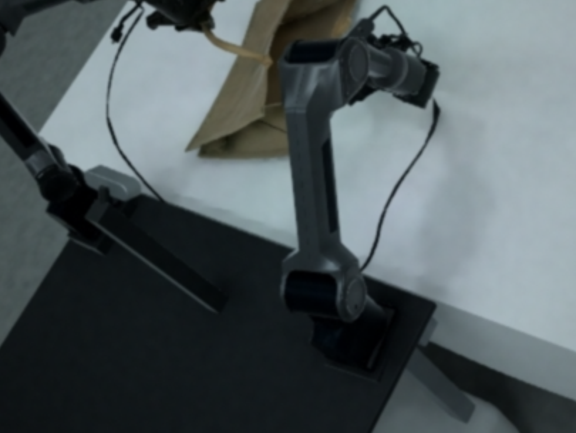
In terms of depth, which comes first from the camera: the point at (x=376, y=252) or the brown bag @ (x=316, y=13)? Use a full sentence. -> Weighing the point at (x=376, y=252) against the brown bag @ (x=316, y=13) for camera distance, the nearer is the point at (x=376, y=252).
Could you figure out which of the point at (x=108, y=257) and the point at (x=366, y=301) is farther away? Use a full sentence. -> Depth comparison of the point at (x=108, y=257) and the point at (x=366, y=301): the farther is the point at (x=108, y=257).
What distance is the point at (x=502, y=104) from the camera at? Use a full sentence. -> The point at (x=502, y=104) has a depth from the camera of 143 cm.
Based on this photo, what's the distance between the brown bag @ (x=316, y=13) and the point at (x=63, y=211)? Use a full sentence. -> The straight-line distance between the brown bag @ (x=316, y=13) and the point at (x=63, y=211) is 61 cm.
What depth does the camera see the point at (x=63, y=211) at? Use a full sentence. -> The point at (x=63, y=211) lies at roughly 154 cm from the camera.
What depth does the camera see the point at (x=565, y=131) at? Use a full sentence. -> Seen from the camera, the point at (x=565, y=131) lies at a depth of 134 cm.
